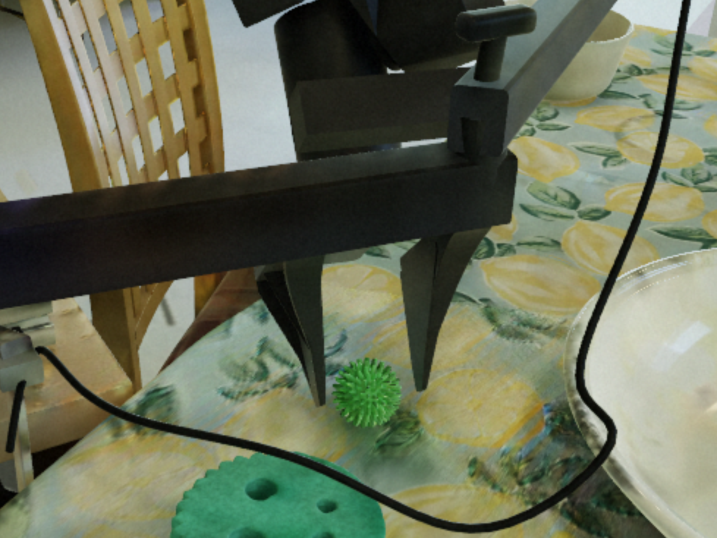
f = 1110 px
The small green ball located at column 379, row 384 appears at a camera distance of 23.6 in.
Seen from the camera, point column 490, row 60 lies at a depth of 14.6 in.
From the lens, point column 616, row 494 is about 22.9 in away.
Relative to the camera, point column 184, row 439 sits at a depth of 23.7 in.
